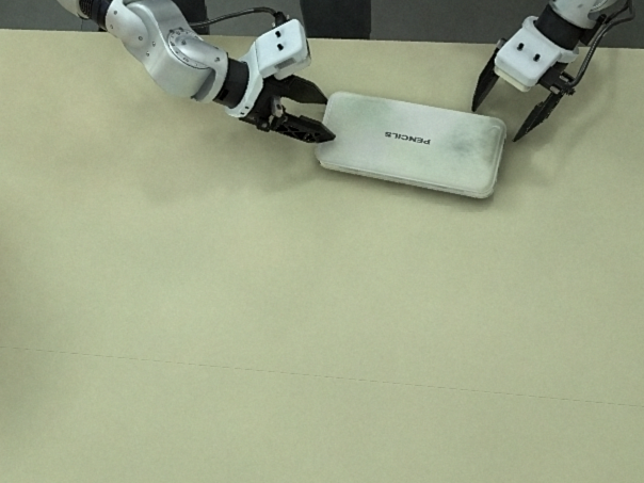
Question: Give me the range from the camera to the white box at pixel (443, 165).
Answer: 40 inches

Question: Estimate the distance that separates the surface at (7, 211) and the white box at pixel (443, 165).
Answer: 20 inches

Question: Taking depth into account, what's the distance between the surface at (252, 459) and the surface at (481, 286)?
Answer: 12 inches

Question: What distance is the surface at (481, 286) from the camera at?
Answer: 40 inches

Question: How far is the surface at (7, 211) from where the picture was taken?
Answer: 44 inches

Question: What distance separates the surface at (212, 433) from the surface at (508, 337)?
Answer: 13 inches

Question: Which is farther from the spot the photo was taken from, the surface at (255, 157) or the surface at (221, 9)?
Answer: The surface at (221, 9)

